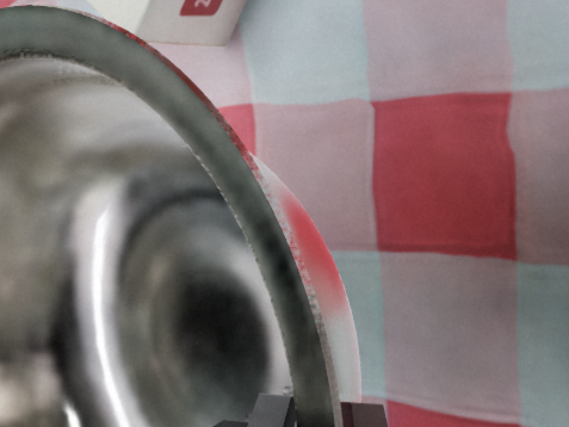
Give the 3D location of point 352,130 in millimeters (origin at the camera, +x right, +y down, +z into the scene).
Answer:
(18, -22, 258)

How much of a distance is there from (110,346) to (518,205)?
0.331ft

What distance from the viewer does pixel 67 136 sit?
0.672 feet

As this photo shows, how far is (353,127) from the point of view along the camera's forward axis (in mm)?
258

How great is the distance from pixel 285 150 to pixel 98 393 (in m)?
0.085

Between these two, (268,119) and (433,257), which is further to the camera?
(268,119)

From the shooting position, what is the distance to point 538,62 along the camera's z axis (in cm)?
22.1

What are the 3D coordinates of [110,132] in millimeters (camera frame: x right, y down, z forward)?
(-36, -17, 204)

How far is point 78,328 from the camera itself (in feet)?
0.762

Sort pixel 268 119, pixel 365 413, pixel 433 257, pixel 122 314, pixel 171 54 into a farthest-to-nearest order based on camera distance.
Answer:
pixel 171 54 → pixel 268 119 → pixel 433 257 → pixel 122 314 → pixel 365 413

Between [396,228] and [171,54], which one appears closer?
[396,228]

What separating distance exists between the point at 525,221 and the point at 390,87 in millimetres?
49

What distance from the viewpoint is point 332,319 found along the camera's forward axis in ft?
0.526

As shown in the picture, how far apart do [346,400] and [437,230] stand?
0.092 meters

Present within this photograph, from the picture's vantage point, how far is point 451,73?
0.774 feet

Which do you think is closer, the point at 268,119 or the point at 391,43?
the point at 391,43

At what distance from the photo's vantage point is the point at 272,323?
0.643 ft

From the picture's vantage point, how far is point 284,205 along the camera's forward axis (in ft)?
0.542

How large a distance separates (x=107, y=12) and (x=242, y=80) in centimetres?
4.4

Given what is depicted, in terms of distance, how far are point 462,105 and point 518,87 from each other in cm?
1.5

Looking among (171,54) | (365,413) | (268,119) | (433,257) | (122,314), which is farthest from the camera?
(171,54)

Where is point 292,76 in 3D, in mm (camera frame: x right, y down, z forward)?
(2, -37, 268)

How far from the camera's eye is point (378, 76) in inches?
9.84
